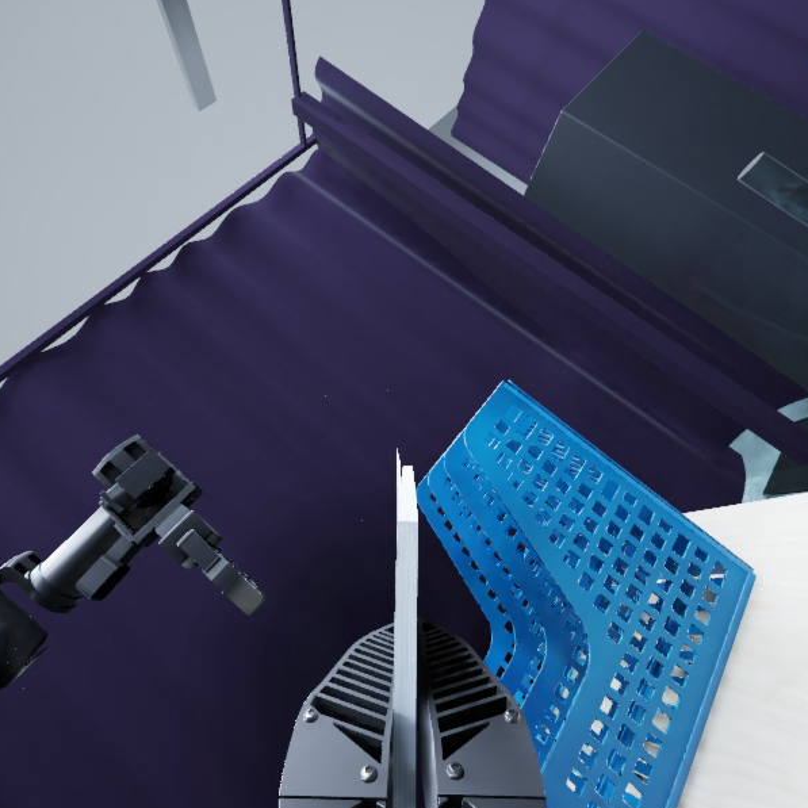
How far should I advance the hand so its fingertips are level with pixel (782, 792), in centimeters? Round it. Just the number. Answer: 13
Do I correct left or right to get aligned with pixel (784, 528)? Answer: right
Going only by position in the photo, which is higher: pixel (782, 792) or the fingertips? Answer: the fingertips
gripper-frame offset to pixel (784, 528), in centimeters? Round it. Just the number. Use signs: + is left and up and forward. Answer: -34, -7, 28
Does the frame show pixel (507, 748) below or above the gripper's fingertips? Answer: below
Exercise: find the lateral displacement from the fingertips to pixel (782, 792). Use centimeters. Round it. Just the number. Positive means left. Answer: -22
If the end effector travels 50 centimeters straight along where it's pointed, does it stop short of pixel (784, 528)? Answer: no
